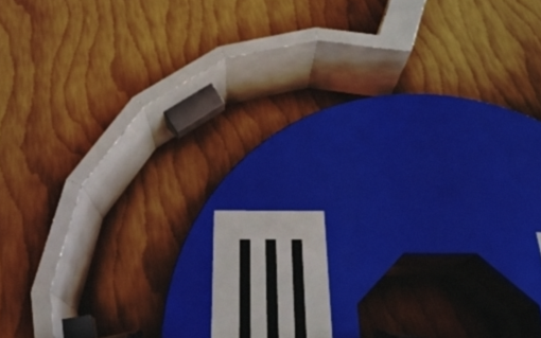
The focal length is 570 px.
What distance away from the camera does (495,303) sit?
0.143 m

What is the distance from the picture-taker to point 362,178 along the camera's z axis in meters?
0.140

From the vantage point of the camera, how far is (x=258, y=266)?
129 millimetres

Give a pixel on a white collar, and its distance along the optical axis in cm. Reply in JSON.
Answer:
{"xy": [279, 60], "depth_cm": 15.8}

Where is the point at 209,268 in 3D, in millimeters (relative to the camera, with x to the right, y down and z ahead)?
(-14, 23, 128)

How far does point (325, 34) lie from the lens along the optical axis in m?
0.155

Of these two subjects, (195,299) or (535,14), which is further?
(535,14)

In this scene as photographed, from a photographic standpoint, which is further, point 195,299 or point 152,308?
point 152,308

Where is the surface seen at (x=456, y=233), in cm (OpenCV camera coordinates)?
(4.3, 1.5, 13.5)

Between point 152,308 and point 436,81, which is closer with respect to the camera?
point 152,308

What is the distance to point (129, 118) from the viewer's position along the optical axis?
141mm

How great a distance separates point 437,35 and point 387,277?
3.26 inches

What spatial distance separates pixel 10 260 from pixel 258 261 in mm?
70

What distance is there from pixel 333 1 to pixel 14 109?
109 millimetres

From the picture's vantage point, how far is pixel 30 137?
163 millimetres

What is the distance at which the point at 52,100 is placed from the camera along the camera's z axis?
16.9cm

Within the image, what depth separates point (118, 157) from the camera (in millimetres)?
143
